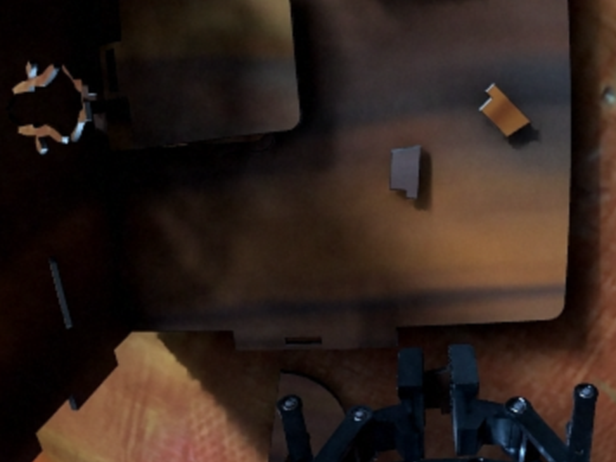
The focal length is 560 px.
Prompt: Tell which is farther away: the surface at (x=298, y=404) or the thin brown panel at (x=118, y=141).
Response: the thin brown panel at (x=118, y=141)

Prompt: Tell which is farther away: the surface at (x=265, y=341) or the small notched block at (x=509, y=121).
Response: the surface at (x=265, y=341)

Prompt: Tell which is farther away: the surface at (x=0, y=175) or the surface at (x=298, y=229).
Response: the surface at (x=298, y=229)

